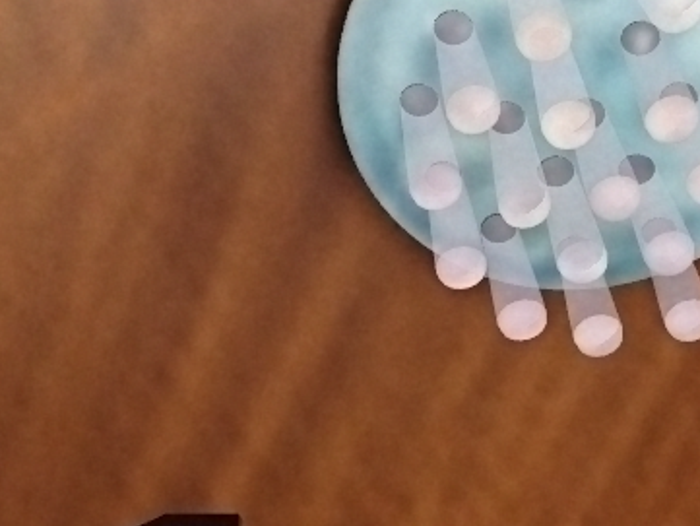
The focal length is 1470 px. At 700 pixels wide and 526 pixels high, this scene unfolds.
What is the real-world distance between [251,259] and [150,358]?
0.048 ft

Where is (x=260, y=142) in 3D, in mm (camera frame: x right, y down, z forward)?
(-8, -11, 134)

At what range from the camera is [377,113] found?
12.2cm

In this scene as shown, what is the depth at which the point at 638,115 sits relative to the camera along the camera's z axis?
4.75 inches

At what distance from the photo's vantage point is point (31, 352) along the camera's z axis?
144mm

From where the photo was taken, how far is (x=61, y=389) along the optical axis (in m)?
0.146

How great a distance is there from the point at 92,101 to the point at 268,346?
3.0 cm

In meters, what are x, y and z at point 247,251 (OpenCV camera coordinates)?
(-0.010, -0.001, 0.139)

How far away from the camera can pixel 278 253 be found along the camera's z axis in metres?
0.140

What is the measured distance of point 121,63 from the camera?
12.9cm

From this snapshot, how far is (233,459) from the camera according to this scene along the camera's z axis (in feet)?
0.498

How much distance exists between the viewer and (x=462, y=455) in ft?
0.503

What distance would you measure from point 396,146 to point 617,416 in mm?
45

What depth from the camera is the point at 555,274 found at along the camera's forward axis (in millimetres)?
132

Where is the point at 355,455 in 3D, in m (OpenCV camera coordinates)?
(0.001, 0.020, 0.153)
